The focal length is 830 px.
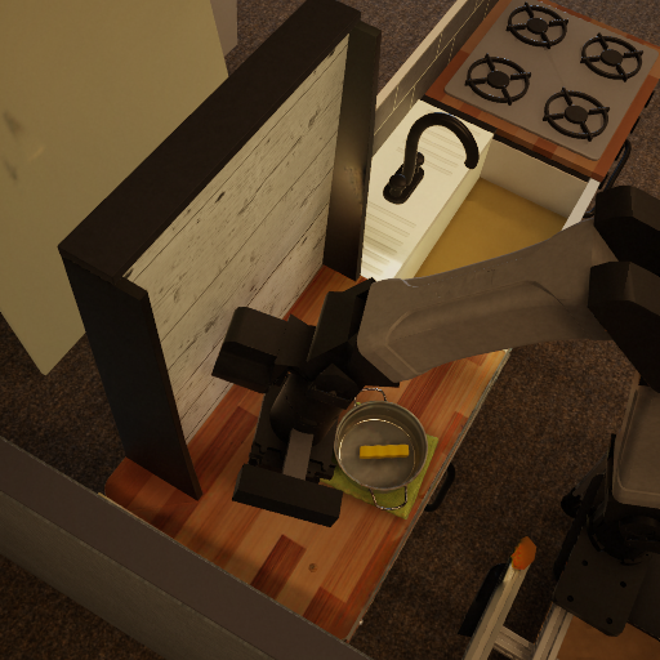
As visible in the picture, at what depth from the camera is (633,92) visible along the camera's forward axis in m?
1.222

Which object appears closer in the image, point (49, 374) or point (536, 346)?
point (49, 374)

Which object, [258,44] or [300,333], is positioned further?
[258,44]

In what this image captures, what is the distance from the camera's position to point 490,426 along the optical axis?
1505 mm

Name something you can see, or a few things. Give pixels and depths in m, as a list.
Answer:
- yellow wavy stick (369, 454): 0.862 m
- black curved handle (451, 472): 1.161 m
- silver metal pot (377, 422): 0.895 m

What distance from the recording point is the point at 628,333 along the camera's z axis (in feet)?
1.606

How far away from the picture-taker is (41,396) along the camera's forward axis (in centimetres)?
146.7

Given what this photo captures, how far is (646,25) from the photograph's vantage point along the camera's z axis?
2161 mm

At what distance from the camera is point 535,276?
0.522m

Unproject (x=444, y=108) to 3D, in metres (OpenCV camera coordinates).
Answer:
(0.162, -0.315, 1.179)

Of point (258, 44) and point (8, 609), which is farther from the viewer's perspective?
point (258, 44)

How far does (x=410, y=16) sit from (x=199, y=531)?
1656mm

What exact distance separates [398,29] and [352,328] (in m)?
1.645

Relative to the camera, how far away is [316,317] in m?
0.975

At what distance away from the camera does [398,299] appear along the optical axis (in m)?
0.597

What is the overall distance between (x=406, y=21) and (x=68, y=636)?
5.285ft

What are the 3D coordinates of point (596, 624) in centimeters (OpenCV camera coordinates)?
(25.2, 27.8, 78.3)

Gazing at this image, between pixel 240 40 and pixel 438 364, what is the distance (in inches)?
63.29
